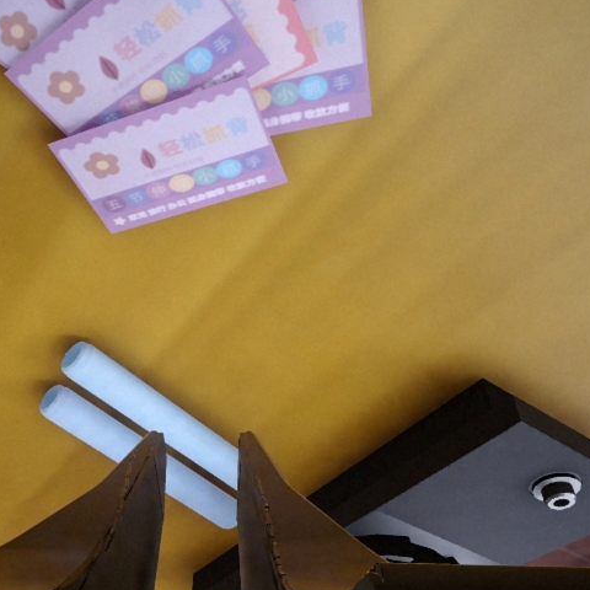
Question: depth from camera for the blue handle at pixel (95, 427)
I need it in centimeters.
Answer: About 25.0 cm from the camera.

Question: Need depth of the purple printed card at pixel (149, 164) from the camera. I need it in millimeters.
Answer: 178 mm or so.

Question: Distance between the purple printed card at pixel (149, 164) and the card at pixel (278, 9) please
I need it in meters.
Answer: About 0.050 m, straight-line.

